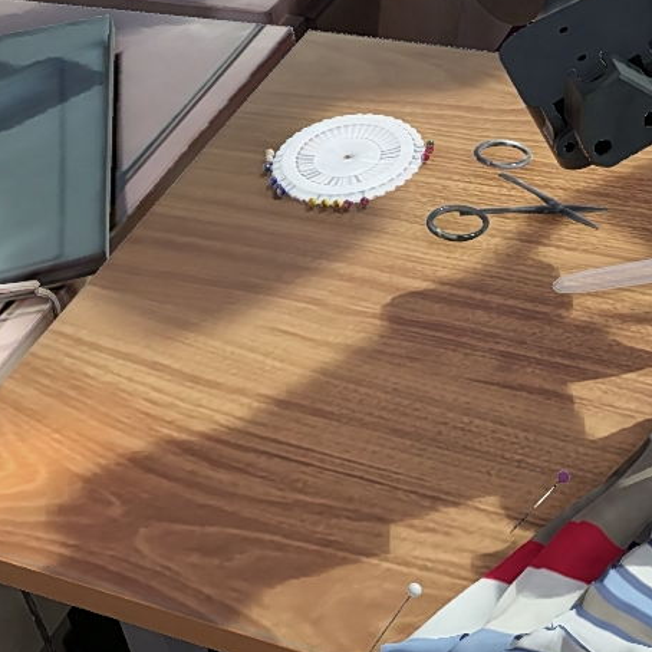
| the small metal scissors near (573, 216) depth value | 75.1 centimeters. |
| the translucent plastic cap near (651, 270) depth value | 70.4 centimeters. |
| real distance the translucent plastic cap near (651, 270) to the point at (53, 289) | 29.0 centimeters. |
